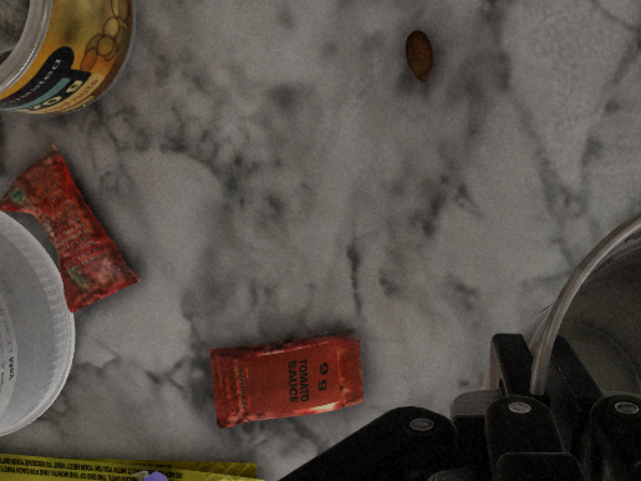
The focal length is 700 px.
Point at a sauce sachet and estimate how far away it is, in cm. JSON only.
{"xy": [326, 364], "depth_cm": 30.3}
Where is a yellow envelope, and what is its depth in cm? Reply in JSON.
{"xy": [228, 467], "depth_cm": 32.7}
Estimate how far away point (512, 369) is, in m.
0.147
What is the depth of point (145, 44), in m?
0.291
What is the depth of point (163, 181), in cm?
30.3
